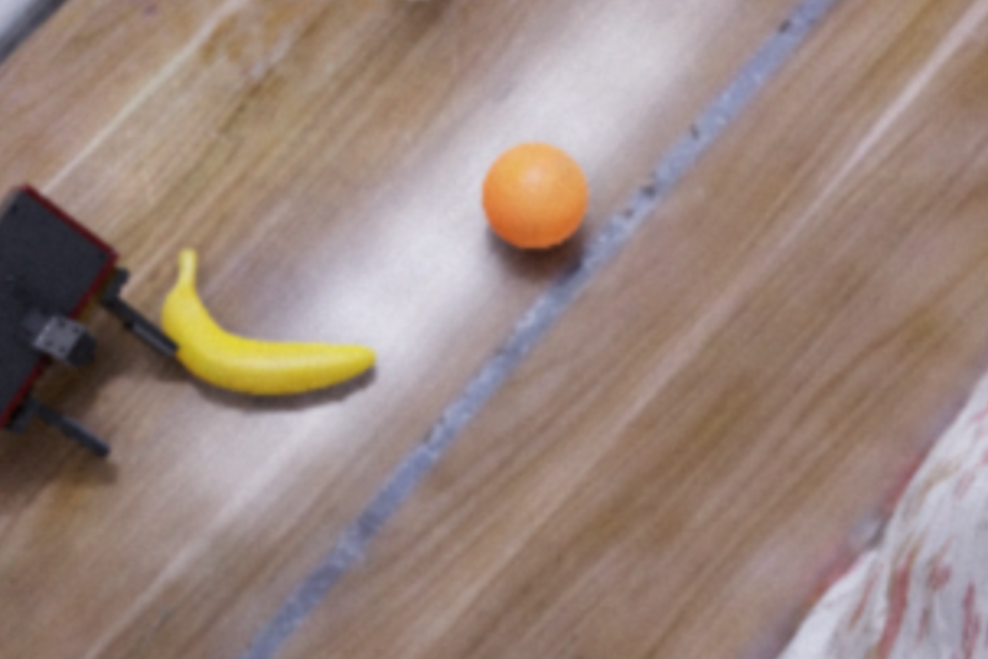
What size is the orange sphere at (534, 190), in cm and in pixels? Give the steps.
True size ≈ 7.3 cm
Opposite edges: (534, 144), (534, 247)
Apparent size = 247 - 144 = 103 px
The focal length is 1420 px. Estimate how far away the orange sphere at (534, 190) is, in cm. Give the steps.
Depth = focal length * true size / apparent size = 1420 * 7.3 / 103 = 100.6 cm
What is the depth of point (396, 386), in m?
1.034
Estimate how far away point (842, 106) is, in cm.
106.1
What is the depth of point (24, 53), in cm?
115.0
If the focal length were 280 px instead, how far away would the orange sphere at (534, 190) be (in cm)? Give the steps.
Depth = focal length * true size / apparent size = 280 * 7.3 / 103 = 19.8 cm
